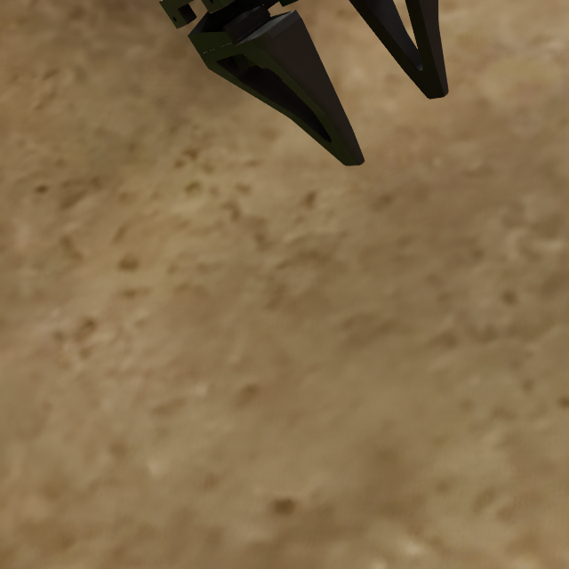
1. Of the two, the surface at (265,53) and the surface at (388,7), which is closest to the camera?
the surface at (265,53)
2. Find the distance between the surface at (225,46) and the camera.
about 41.9 cm
3. How far from the camera would you say the surface at (292,109) is?
about 44.6 cm
4. Using depth, how far is the surface at (388,7) from the surface at (225,46)?
about 8.9 cm
5. distance from camera to the surface at (195,29)?
about 44.3 cm
6. Give the depth of the surface at (419,80) relative to the camera.
about 46.5 cm
7. how far away is the surface at (239,64) from the camera in this shot
about 43.9 cm
